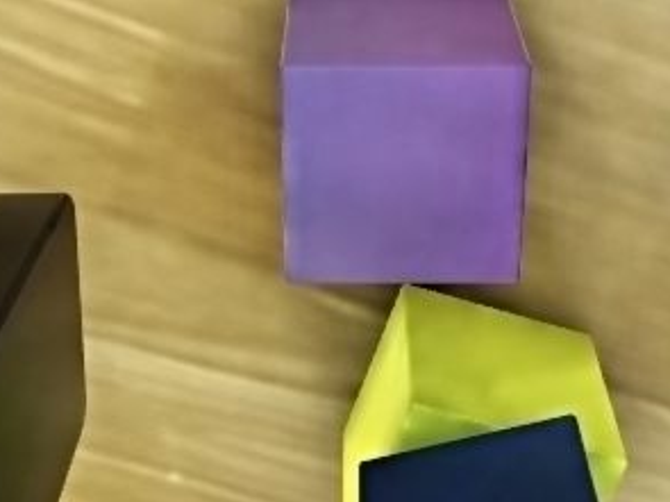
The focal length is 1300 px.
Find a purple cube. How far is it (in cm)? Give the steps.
Location: (432, 176)
Edge pixels: (282, 134), (528, 134)
Size in pixels = 528 - 282 = 246 px
True size ≈ 2.5 cm
Depth = focal length × true size / size in pixels = 1300 × 2.5 / 246 = 13.2 cm
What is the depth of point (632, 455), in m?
0.180
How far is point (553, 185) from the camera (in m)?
0.163
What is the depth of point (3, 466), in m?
0.084
